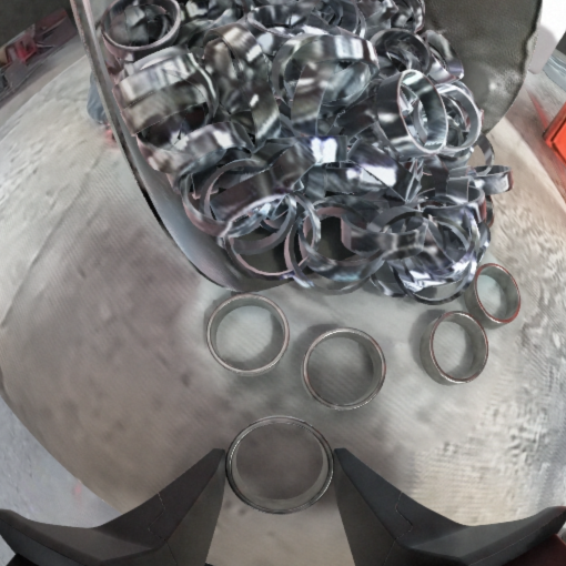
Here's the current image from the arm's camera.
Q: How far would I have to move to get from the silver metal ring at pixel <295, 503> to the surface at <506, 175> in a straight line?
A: 20.5 cm
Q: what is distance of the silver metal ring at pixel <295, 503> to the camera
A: 8.6 cm
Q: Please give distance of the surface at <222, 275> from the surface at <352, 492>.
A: 9.5 cm
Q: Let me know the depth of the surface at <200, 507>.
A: 6.2 cm
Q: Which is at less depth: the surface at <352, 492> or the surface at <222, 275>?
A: the surface at <352, 492>
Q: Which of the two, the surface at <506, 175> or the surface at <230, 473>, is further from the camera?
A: the surface at <506, 175>
